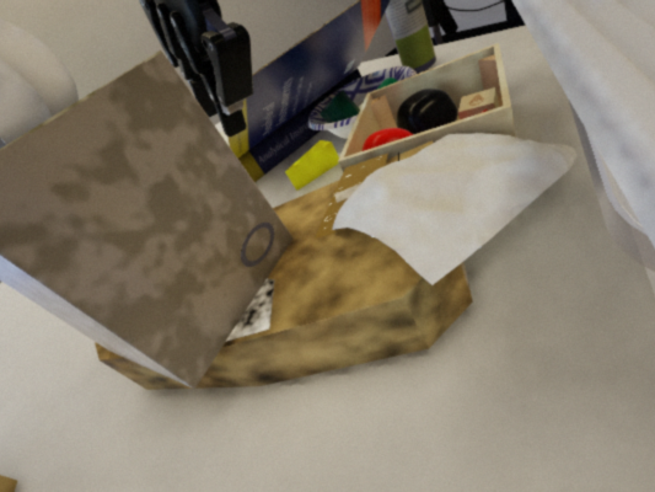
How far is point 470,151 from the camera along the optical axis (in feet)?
0.725

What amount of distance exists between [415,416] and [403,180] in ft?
0.425

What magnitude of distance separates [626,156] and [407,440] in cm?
15.1

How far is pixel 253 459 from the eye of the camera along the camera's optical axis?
200 millimetres

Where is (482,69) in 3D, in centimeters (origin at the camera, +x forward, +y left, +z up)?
(32.5, -14.5, 16.5)

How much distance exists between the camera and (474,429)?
161mm

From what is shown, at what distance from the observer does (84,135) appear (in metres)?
0.143

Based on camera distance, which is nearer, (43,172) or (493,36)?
(43,172)

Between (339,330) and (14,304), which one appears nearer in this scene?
(339,330)

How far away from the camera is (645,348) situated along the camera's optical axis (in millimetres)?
154

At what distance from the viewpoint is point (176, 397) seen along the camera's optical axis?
0.264 m

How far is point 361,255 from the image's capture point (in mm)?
199

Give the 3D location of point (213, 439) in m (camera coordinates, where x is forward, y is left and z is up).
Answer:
(0.222, 0.073, -0.124)

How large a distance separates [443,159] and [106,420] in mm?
328

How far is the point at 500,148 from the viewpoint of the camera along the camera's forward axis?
216 millimetres

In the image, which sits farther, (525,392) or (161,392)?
(161,392)

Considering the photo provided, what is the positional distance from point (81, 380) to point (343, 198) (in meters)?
0.317
